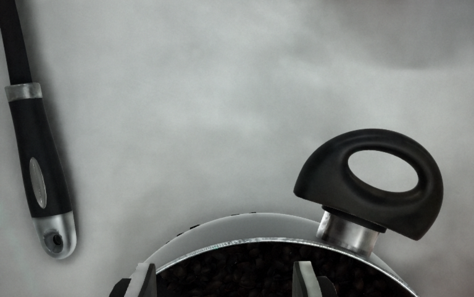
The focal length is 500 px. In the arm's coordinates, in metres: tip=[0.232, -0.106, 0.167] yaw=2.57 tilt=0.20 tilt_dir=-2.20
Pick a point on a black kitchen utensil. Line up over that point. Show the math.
Black kitchen utensil: at (42, 187)
Spot straight below the gripper: (227, 193)
Gap right in the image ≈ -0.131 m
Gap up in the image ≈ 0.008 m
Image right, in the arm's axes = (cos(yaw), sin(yaw)) = (cos(2.57), sin(2.57)) = (-0.841, 0.541)
Image up, in the arm's axes = (-sin(yaw), cos(yaw)) = (-0.541, -0.841)
Move = gap right × image right + gap up × image up = -0.131 × (-0.841, 0.541) + 0.008 × (-0.541, -0.841) = (0.106, -0.078) m
New position = tip + move = (0.232, -0.106) + (0.106, -0.078) = (0.338, -0.184) m
Length of the move = √(0.106² + (-0.078)²) = 0.132 m
Lined up already (within 0.02 m)? 0.132 ≥ 0.02, so no
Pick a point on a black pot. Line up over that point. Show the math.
Black pot: at (329, 169)
Spot straight below the gripper: (227, 193)
Gap right in the image ≈ 0.056 m
Gap up in the image ≈ 0.033 m
Image right, in the arm's axes = (cos(yaw), sin(yaw)) = (cos(2.57), sin(2.57)) = (-0.841, 0.541)
Image up, in the arm's axes = (-sin(yaw), cos(yaw)) = (-0.541, -0.841)
Move = gap right × image right + gap up × image up = 0.056 × (-0.841, 0.541) + 0.033 × (-0.541, -0.841) = (-0.065, 0.003) m
New position = tip + move = (0.232, -0.106) + (-0.065, 0.003) = (0.167, -0.103) m
Length of the move = √((-0.065)² + 0.003²) = 0.065 m
Lined up already (within 0.02 m)? 0.065 ≥ 0.02, so no
